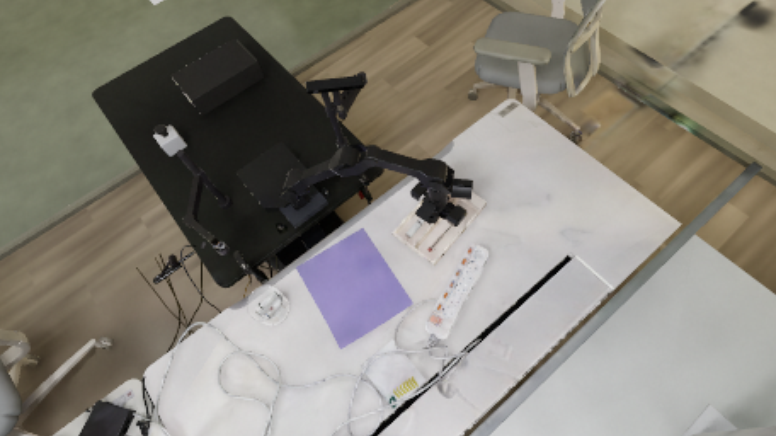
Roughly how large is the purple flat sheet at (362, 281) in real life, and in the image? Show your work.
Physical size ≈ 25.9 cm
Edge pixels: (318, 308), (389, 265)
Apparent size = √((389 - 318)² + (308 - 265)²) = 83 px
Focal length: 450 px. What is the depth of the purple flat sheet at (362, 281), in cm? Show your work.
Depth = focal length · physical size / apparent size = 450 · 25.9 / 83 = 140.4 cm
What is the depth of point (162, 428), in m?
1.275
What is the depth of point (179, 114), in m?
1.847
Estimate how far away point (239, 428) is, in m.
1.285
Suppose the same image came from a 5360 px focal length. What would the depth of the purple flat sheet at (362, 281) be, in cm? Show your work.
Depth = focal length · physical size / apparent size = 5360 · 25.9 / 83 = 1672.6 cm
